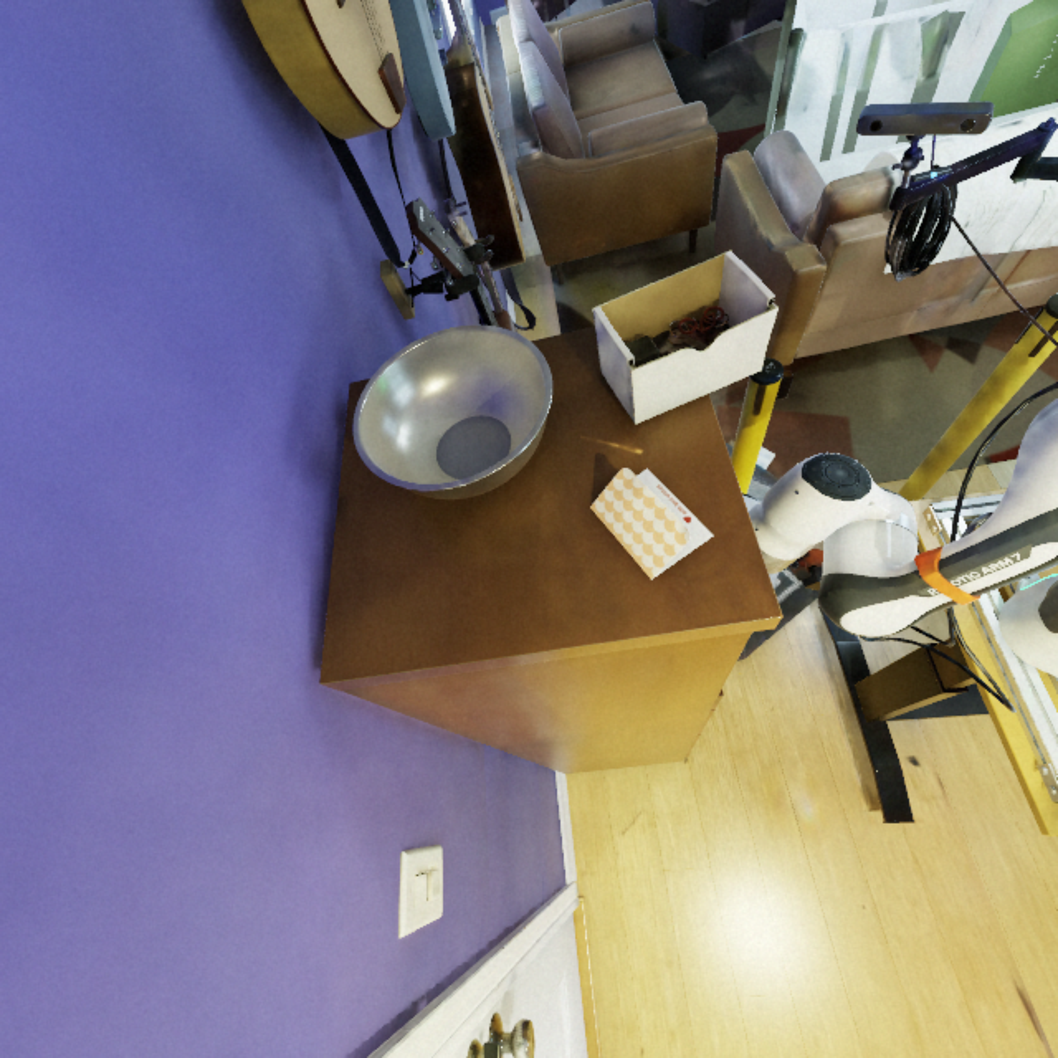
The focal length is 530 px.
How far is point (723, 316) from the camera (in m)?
0.533
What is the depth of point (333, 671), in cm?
48.3
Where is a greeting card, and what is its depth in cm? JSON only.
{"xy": [647, 529], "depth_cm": 46.4}
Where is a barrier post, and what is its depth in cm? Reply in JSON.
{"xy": [1022, 369], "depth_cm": 112.3}
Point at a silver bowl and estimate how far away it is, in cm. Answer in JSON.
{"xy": [452, 420], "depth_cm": 58.8}
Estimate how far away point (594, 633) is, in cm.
44.9
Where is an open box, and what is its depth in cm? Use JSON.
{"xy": [743, 298], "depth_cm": 50.4}
